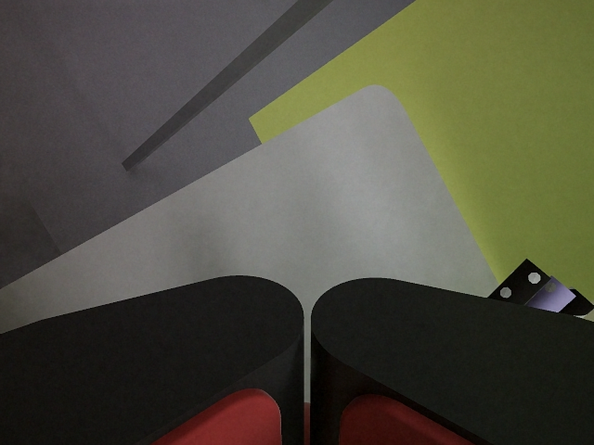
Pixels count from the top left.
how much deeper in the frame is point (251, 22) than point (328, 320)
=> 47.7 inches, approximately.
Estimate the distance between the camera and point (513, 359).
=> Point (513, 359) sits about 2.9 inches away.
How far away does point (312, 319) sit from the point where this was shot?
=> Point (312, 319) sits about 3.3 inches away.
Which one is more distant from the lens: point (291, 32) or point (309, 34)?
=> Point (309, 34) is further.
